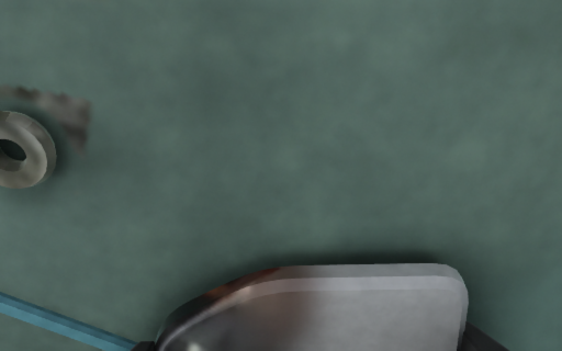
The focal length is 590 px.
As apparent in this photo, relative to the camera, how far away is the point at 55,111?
0.095 meters

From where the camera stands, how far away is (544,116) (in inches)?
3.76

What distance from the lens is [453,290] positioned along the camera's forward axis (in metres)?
0.098

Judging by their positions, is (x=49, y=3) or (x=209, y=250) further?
(x=209, y=250)

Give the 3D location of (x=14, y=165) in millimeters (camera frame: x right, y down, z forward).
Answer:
(-43, -2, 95)

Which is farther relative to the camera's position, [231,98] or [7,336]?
[7,336]

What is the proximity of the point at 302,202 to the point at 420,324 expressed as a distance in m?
0.029

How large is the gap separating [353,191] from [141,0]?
4.6 cm

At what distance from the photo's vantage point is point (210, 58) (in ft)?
0.298

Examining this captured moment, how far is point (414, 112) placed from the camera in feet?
0.312

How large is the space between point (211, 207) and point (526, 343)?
0.069 metres

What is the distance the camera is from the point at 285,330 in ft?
0.332

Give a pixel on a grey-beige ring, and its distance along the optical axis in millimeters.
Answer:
[30,136], 91 millimeters

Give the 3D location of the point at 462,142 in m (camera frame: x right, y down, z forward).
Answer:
(0.030, -0.006, 0.097)

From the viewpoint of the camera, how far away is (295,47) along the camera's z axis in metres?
0.090

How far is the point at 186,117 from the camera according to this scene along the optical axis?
0.095 m
